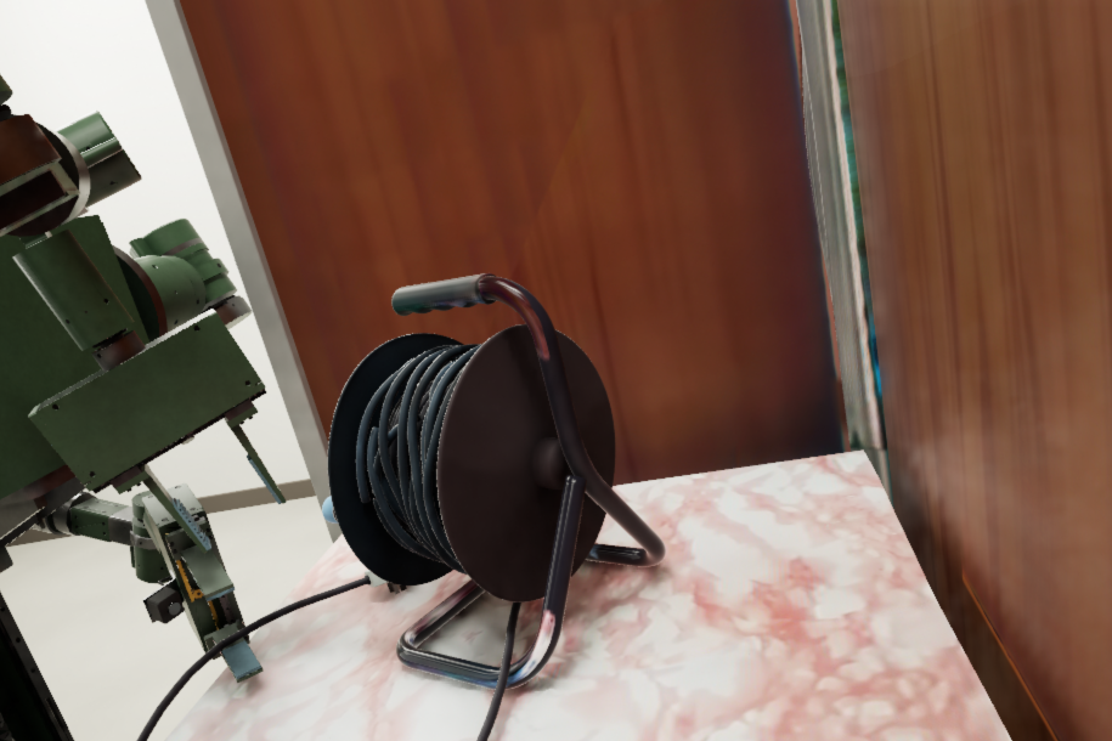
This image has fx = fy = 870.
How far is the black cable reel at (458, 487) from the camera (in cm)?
76.1
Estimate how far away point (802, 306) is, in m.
1.027
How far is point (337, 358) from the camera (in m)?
1.140
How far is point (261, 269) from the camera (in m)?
1.094
